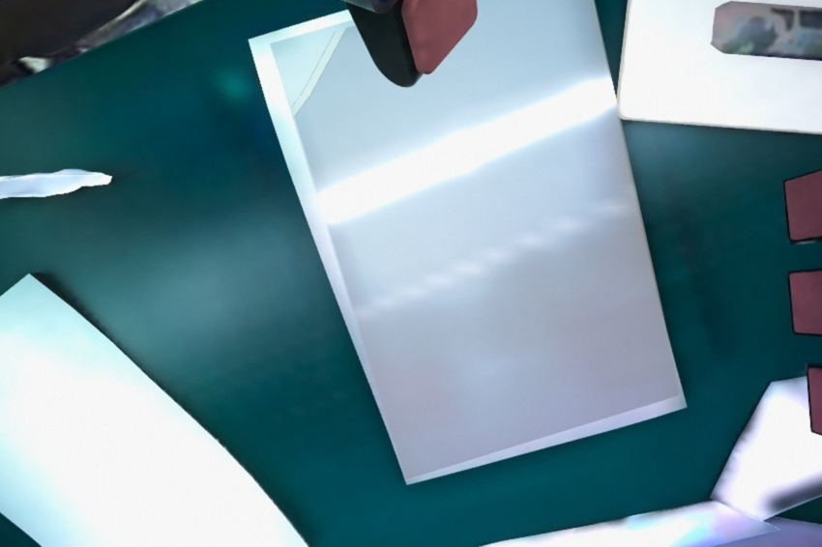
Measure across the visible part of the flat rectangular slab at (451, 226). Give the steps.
True size ≈ 15.8 cm
Opposite edges: (337, 261), (632, 171)
Size in the image = √((632 - 337)² + (261 - 171)²) = 308 px
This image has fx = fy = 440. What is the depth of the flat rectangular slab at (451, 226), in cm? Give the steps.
Distance from the camera = focal length × true size / size in the image = 440 × 15.8 / 308 = 22.6 cm
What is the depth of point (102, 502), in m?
0.26
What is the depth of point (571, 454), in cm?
25.6
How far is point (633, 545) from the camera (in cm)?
25.9
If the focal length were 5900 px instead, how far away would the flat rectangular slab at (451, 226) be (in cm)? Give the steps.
Distance from the camera = focal length × true size / size in the image = 5900 × 15.8 / 308 = 302.7 cm
